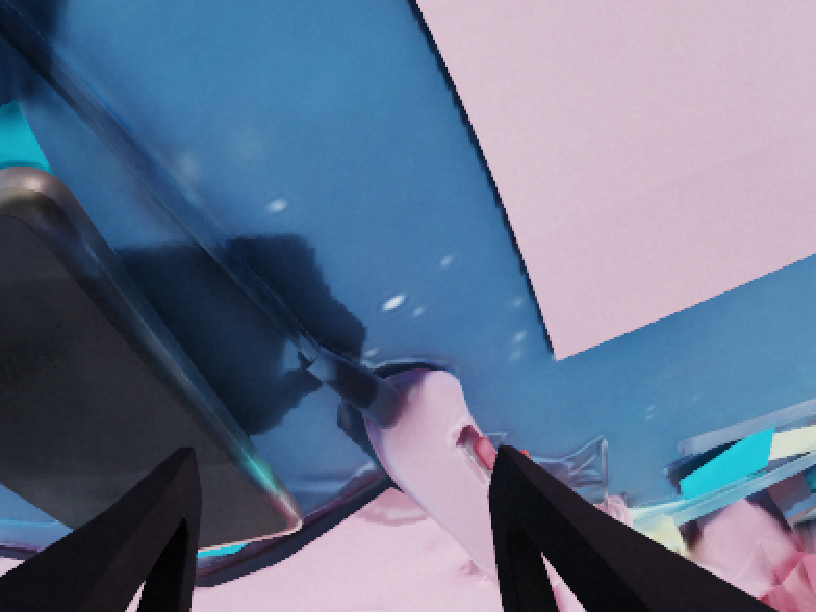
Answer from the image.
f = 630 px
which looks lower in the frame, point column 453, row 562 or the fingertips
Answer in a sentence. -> In the frame, point column 453, row 562 appears lower than the fingertips.
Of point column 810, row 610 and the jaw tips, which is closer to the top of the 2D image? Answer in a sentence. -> The jaw tips are nearer the top of the 2D image than point column 810, row 610.
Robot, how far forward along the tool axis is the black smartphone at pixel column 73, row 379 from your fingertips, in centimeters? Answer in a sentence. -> The fingertips would come level with the black smartphone at pixel column 73, row 379 after a forward move of 2.2 centimeters.
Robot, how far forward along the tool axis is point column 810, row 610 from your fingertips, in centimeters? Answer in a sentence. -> The fingertips would come level with point column 810, row 610 after a forward move of 5.2 centimeters.
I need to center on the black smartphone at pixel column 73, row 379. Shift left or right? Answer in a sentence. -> Aligning the TCP with the black smartphone at pixel column 73, row 379 requires a shift to the left.
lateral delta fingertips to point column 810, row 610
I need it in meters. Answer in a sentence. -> The sideways correction needed to align the end effector with point column 810, row 610 is 0.272 meters right.
